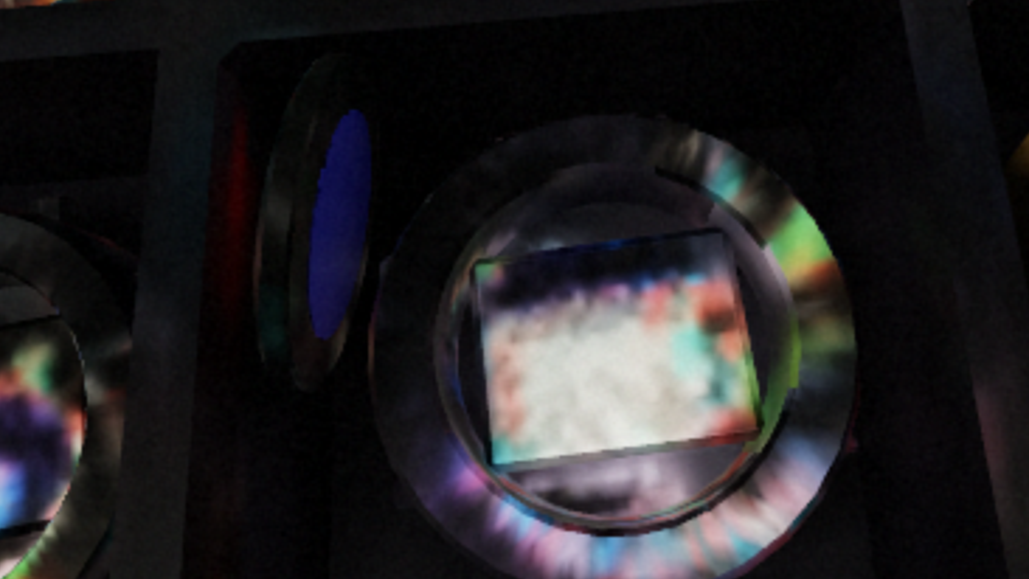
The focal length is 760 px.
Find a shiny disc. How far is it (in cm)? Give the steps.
Pixel: (583, 304)
Endpoints: (368, 368), (863, 352)
Size in pixels = sqrt((863 - 368)^2 + (368 - 352)^2) = 495 px
Actual size: about 4.7 cm
Distance = focal length * actual size / size in pixels = 760 * 4.7 / 495 = 7.2 cm
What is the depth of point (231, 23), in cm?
7.2
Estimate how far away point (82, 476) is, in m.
0.072
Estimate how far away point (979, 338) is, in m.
0.061
